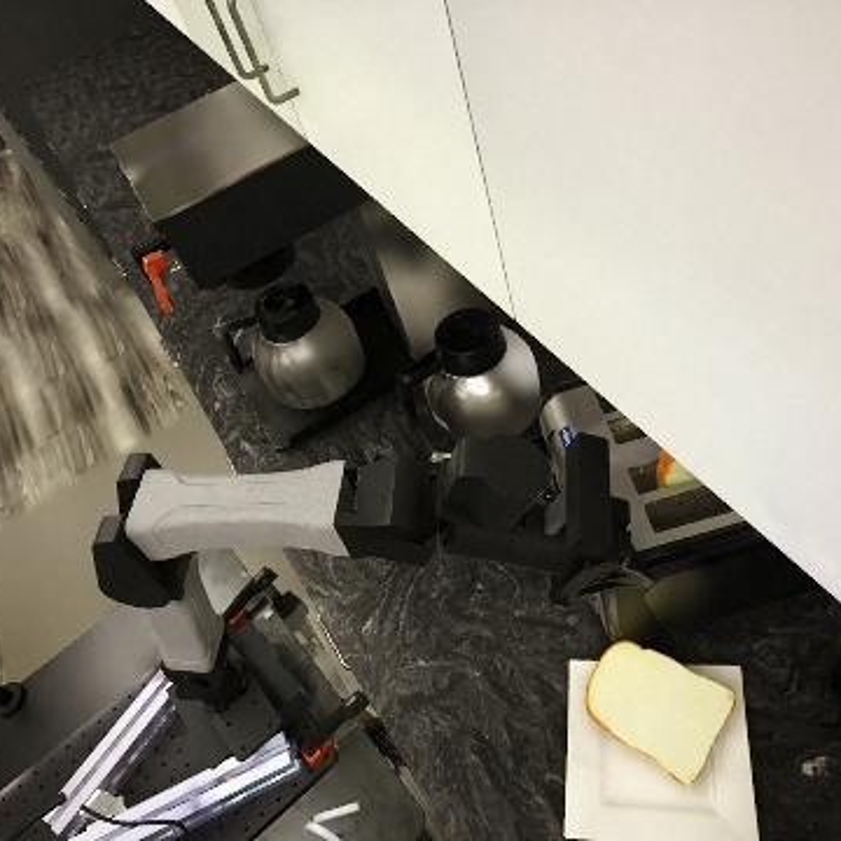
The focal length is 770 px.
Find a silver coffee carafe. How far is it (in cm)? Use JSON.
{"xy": [323, 372], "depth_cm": 115.8}
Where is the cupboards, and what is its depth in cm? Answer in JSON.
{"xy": [372, 129], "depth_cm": 64.4}
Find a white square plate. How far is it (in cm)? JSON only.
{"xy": [606, 790], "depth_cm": 79.2}
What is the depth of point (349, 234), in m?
1.503
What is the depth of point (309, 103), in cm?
76.4
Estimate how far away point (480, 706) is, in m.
0.881
